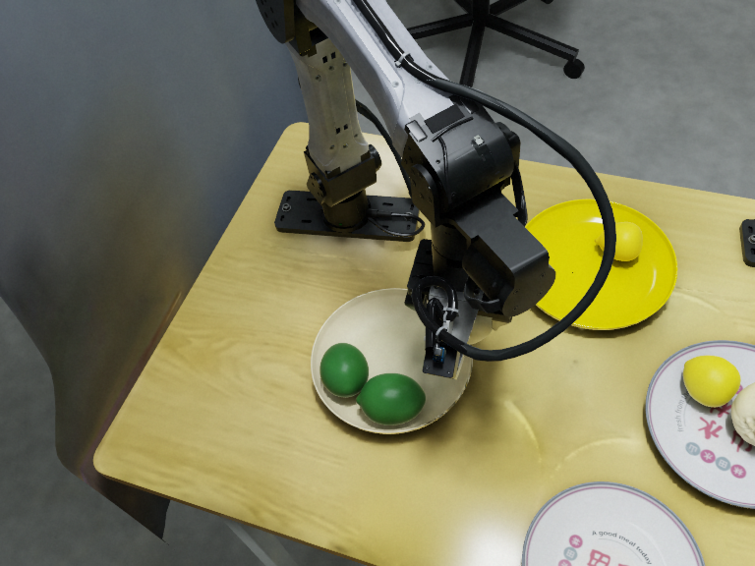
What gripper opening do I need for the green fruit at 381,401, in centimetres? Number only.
7
